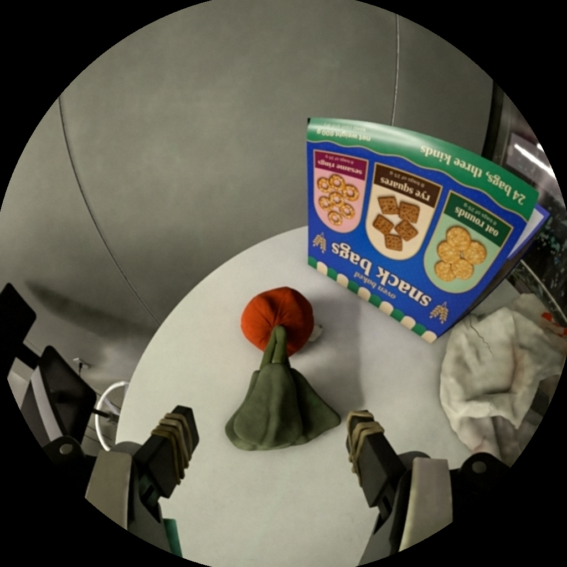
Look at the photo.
Give the straight-line distance between the surface at (354, 373) and the tool tip.
Answer:
163 mm
gripper has to go right for the blue box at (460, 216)? (yes/no)
Answer:
Yes
How far should the fingers shift up or down, in the wrist frame, to be in line with the blue box?
Answer:
Up 121 mm
how far do I still have to push forward to be even with the green plush toy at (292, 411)
Answer:
70 mm
what correction lines the end effector up with the surface at (198, 422)? horizontal and vertical
Answer:
Left 85 mm; down 84 mm
